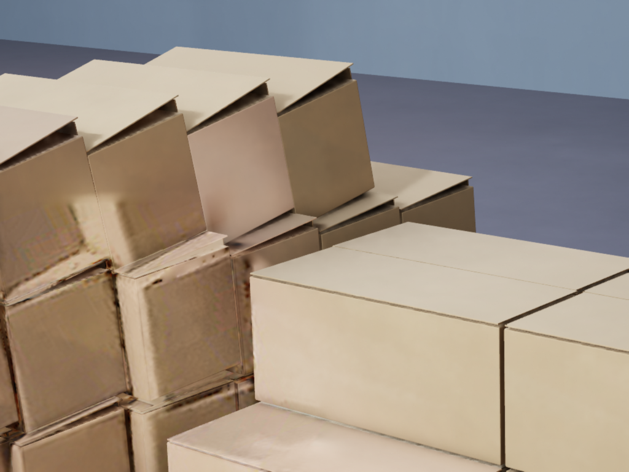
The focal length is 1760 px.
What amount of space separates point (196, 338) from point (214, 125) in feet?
0.52

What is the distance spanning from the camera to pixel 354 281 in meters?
1.21

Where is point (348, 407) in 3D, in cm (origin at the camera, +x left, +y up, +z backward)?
(-2.3, -11.7, -120.1)

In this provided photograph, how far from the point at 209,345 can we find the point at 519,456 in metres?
0.28

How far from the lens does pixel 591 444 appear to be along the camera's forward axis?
1.07 meters

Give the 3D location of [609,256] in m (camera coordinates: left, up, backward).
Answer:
(-0.209, -0.015, -1.247)

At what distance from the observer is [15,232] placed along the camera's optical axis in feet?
3.86

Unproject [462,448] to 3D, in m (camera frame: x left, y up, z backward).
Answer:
(-0.096, -0.138, -1.140)

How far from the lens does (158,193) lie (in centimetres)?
125.9

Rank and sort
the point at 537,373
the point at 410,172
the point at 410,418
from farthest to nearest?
the point at 410,172, the point at 410,418, the point at 537,373

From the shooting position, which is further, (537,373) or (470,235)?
(470,235)

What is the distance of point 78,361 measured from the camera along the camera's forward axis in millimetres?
1226

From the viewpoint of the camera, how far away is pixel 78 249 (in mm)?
1216

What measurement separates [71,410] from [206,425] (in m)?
0.10

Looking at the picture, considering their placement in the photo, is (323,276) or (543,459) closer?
(543,459)

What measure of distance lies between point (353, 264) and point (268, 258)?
3.51 inches

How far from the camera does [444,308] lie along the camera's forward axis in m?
1.14

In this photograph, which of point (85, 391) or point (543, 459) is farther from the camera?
point (85, 391)

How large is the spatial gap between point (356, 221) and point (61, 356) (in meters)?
0.28

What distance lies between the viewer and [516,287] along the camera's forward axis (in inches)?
46.30

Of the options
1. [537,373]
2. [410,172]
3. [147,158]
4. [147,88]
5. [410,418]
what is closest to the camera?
[537,373]

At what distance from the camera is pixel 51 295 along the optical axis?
3.941ft

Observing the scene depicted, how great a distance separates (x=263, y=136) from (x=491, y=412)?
31.7 centimetres
